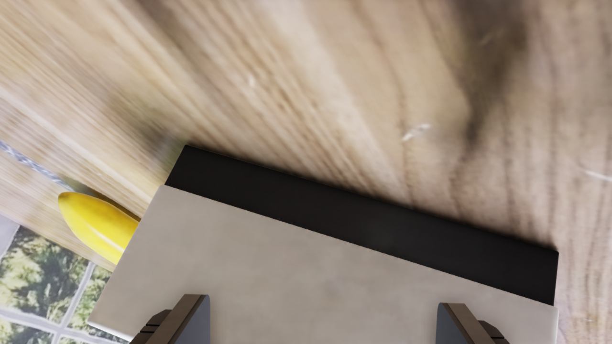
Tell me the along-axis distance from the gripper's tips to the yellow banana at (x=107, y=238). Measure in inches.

7.0 inches

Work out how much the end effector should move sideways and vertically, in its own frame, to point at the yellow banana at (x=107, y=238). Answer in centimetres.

Left 14.7 centimetres / down 2.0 centimetres

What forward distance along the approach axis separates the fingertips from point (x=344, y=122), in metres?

0.017 metres

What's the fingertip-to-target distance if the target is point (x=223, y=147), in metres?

0.090 metres

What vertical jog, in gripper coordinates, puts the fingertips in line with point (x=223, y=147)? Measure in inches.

Up 2.0 inches

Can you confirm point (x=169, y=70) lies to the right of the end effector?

No

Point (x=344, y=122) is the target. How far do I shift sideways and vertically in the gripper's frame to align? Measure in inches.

Right 0.3 inches / up 2.4 inches

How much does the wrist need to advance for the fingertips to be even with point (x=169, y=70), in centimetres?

2.5 centimetres

